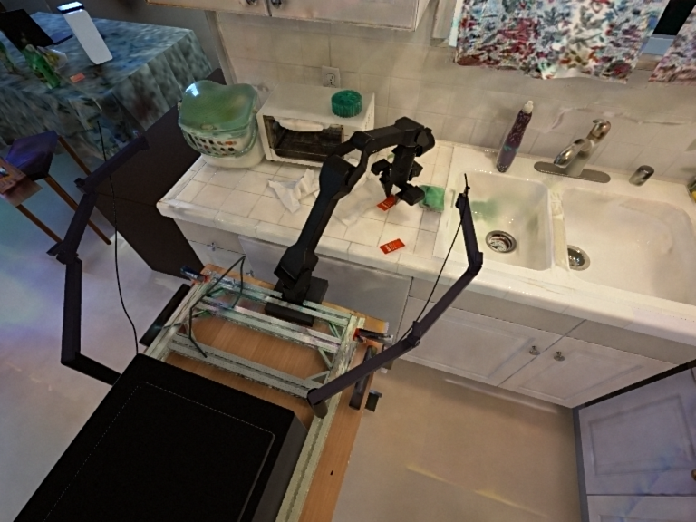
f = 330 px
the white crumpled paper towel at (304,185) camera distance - 111.9 cm
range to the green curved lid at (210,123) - 105.0 cm
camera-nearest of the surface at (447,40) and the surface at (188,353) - the surface at (188,353)
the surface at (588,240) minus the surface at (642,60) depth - 33.2 cm
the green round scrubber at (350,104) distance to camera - 103.2 cm
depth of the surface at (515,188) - 121.3 cm
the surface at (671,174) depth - 114.0 cm
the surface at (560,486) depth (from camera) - 139.3 cm
